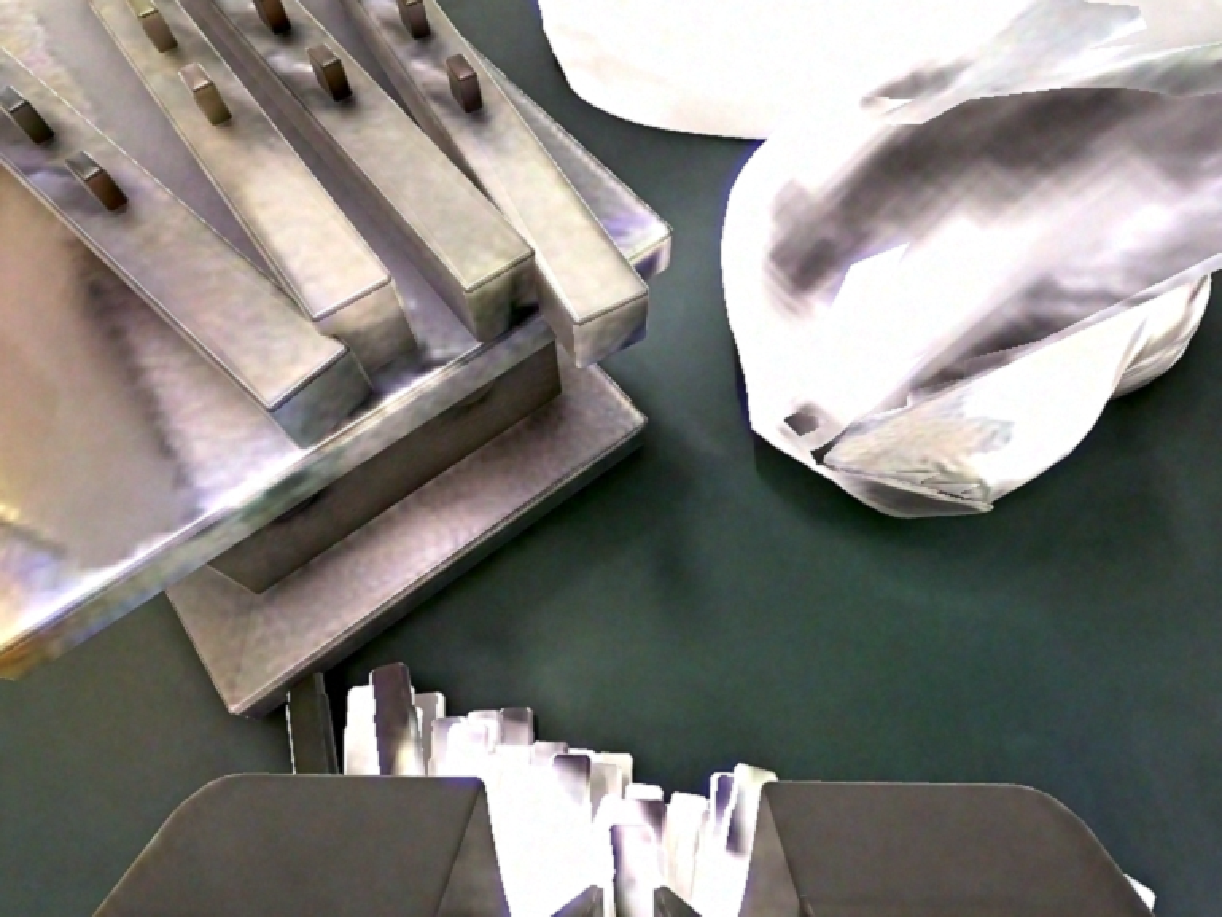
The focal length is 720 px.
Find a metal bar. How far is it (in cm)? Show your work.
Location: (209, 311)
Edge pixels: (125, 283), (193, 212)
Size in pixels = sqrt((193 - 125)^2 + (283 - 212)^2) = 98 px
Real size ≈ 1.9 cm
Depth = focal length * real size / size in pixels = 720 * 1.9 / 98 = 14.0 cm
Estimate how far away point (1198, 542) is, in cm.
23.9
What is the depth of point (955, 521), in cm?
24.3
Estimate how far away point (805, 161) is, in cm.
17.9
